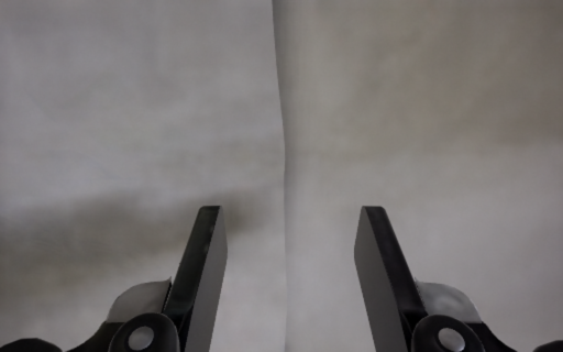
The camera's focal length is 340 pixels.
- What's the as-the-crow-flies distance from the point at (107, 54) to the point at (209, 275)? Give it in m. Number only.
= 0.067
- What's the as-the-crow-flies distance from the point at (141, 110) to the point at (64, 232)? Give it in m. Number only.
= 0.069
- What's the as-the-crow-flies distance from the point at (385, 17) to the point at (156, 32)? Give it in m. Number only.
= 0.065
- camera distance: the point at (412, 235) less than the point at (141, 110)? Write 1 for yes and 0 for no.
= 0
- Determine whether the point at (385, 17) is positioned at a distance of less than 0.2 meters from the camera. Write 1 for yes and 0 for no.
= 1
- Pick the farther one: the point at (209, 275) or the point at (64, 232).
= point at (64, 232)
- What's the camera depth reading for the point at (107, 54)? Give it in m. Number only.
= 0.096
